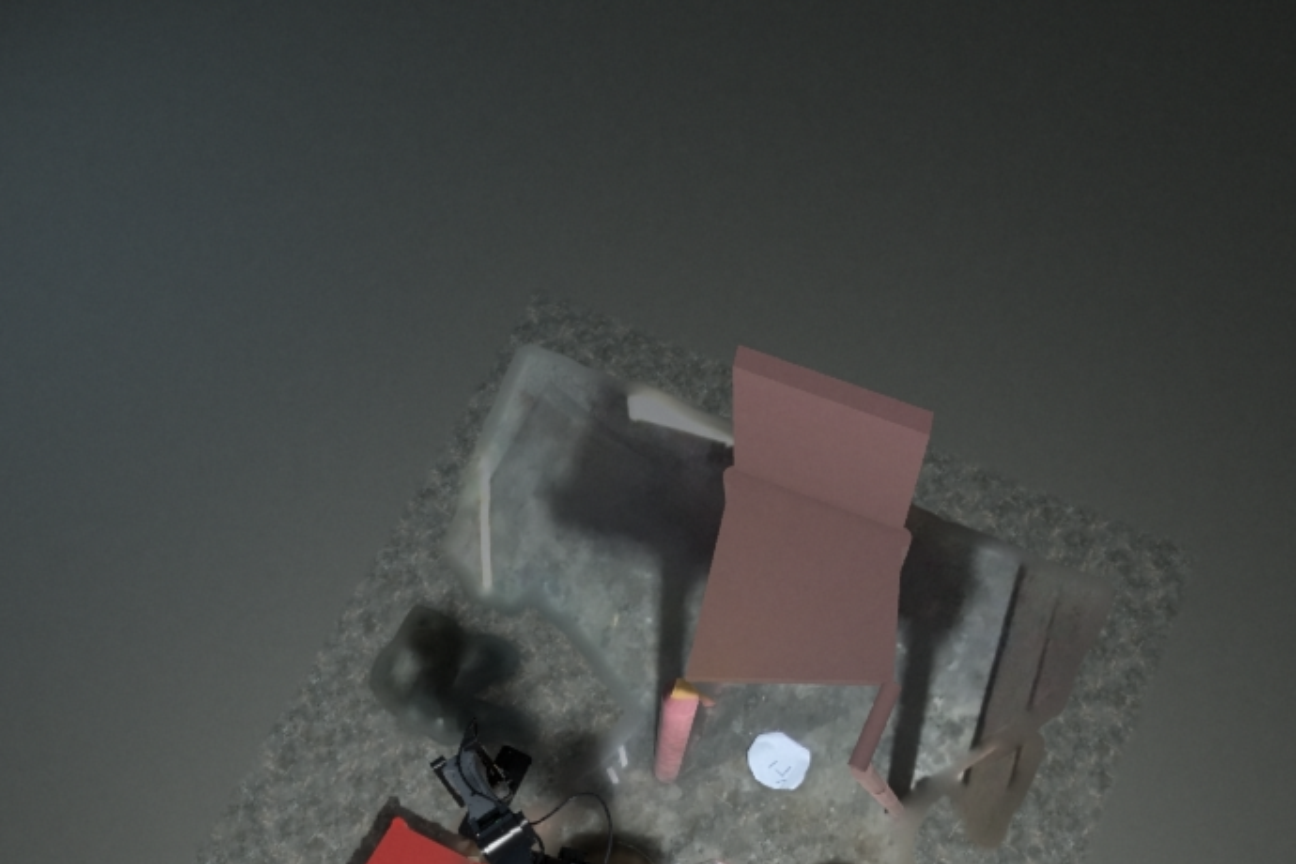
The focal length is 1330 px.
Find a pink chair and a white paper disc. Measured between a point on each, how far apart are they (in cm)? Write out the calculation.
Pink chair: pixel (782, 571), depth ≈ 238.4 cm
White paper disc: pixel (774, 767), depth ≈ 271.7 cm
Difference across the image ≈ 40.6 cm
Depth difference = 271.7 − 238.4 = 33.3 cm
Distance = √(difference across the image² + depth difference²) = √(40.6² + 33.3²) = 52.5 cm
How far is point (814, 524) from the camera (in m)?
2.418
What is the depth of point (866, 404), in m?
2.093
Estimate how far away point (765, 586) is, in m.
2.374
